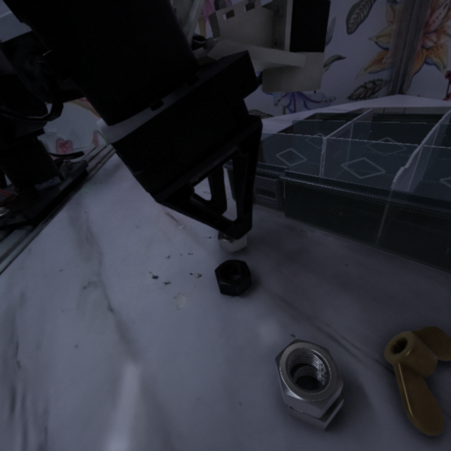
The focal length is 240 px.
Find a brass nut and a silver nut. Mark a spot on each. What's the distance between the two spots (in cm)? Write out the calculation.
Brass nut: at (414, 354), depth ≈ 10.0 cm
Silver nut: at (314, 357), depth ≈ 10.2 cm
Gap across the image ≈ 4.2 cm
Depth gap = 10.2 - 10.0 = 0.2 cm
Straight-line distance = √(gap across the image² + depth gap²) = √(4.2² + 0.2²) = 4.2 cm
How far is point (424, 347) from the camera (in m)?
0.10
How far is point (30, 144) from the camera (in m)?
0.33
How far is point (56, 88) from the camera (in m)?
0.10
